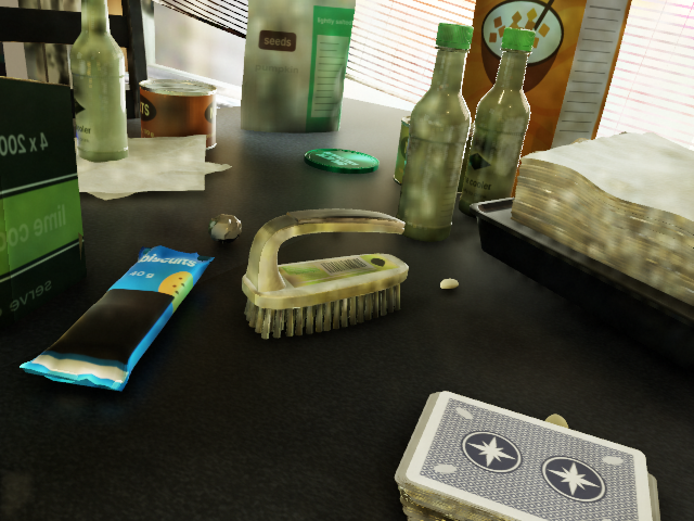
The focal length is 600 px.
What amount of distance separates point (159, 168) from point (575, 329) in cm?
39.6

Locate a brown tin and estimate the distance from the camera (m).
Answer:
(176, 101), 0.644 m

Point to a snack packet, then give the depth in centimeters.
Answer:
(91, 356), 28.0 centimeters

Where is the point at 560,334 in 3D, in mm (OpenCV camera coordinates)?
(132, 46, 375)

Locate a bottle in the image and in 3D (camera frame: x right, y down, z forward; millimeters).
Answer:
(498,137), at (132, -108, 527)

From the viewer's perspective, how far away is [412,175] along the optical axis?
478 mm

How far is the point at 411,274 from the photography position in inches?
17.11

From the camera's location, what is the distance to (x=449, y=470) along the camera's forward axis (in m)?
0.232

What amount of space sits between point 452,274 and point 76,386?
0.868ft

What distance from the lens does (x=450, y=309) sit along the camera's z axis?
1.279 ft

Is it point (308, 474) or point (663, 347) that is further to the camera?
point (663, 347)

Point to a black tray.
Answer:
(538, 259)

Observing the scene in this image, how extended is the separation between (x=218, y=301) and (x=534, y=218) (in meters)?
0.244

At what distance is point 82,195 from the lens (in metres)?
0.510

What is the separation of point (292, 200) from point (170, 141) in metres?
0.177

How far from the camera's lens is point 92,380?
26.9cm

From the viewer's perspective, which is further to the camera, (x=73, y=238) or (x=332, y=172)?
(x=332, y=172)

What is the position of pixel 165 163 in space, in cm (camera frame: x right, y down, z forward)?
(-17.8, -9.5, 59.0)

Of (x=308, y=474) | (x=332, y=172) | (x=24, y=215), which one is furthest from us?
(x=332, y=172)

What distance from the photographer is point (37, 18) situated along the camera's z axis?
3.399 feet

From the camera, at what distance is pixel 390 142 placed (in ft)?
2.697

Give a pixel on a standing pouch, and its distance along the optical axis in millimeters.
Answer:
(299, 62), 780 millimeters
